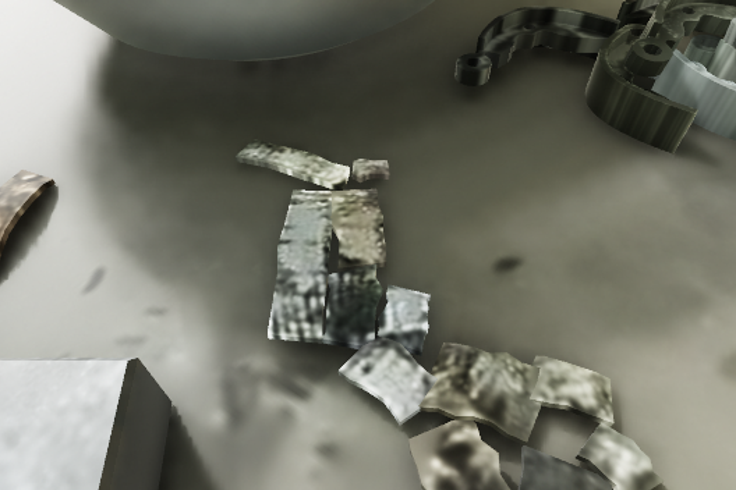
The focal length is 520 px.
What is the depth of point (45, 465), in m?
0.127
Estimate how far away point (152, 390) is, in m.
0.156
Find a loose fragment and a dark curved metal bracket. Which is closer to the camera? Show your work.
Loose fragment: pixel (391, 369), depth ~ 16.6 cm
Dark curved metal bracket: pixel (523, 31), depth ~ 27.2 cm
Comparison: 16.6 < 27.2
Answer: loose fragment
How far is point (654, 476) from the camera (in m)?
0.143
